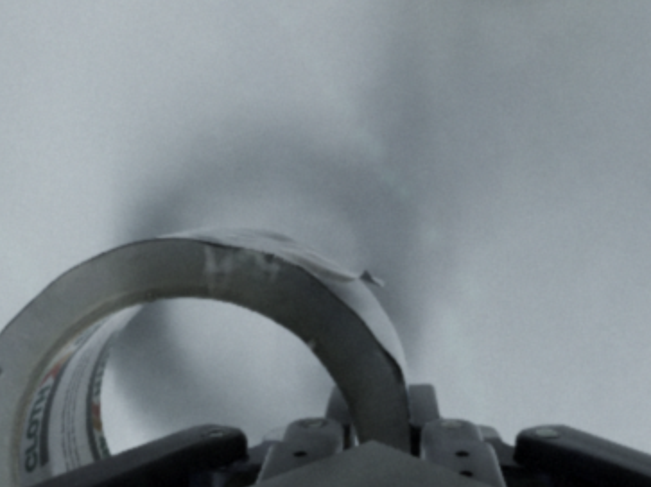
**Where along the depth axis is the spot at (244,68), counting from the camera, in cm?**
24.5 cm.

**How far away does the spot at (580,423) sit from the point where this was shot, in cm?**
24.7 cm.

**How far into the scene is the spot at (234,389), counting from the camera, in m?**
0.256 m.

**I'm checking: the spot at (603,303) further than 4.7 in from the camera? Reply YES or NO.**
YES.

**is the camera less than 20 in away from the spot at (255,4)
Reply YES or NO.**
YES.

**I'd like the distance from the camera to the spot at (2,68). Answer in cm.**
25.1 cm.

